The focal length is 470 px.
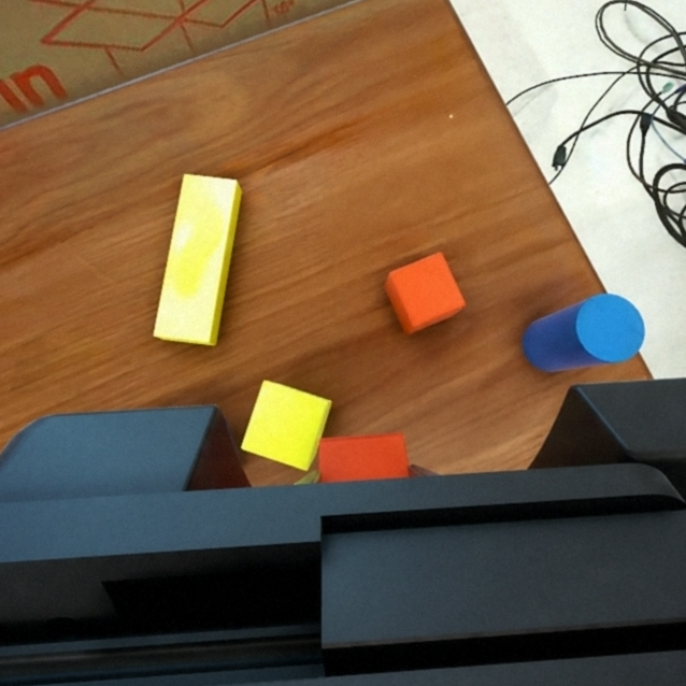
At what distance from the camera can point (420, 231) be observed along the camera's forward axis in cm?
26.6

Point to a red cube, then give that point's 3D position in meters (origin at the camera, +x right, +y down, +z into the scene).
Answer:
(433, 283), at (0.045, -0.030, 0.232)

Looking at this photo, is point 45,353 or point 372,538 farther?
point 45,353

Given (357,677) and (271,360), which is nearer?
(357,677)

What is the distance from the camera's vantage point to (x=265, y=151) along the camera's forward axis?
27.2 cm

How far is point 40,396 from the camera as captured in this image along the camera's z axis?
25.5cm

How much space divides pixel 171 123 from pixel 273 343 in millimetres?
145

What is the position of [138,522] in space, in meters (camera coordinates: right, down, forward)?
(-0.015, 0.013, 0.036)

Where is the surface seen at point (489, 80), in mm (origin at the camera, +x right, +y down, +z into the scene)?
(90, -161, 279)

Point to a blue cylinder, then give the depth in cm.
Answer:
(574, 340), 20.0 cm

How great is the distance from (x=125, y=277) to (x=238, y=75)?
5.44 inches

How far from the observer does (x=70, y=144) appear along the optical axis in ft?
0.893

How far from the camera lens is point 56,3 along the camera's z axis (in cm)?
24.9

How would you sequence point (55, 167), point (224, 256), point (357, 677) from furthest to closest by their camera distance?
point (55, 167) → point (224, 256) → point (357, 677)

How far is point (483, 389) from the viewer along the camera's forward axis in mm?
255

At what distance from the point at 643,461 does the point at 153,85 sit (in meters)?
0.320

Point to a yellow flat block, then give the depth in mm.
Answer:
[200,305], 246 mm

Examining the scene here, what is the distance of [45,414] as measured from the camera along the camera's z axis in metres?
0.254

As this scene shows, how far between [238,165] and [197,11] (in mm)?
101

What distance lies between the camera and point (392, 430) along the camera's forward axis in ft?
0.829
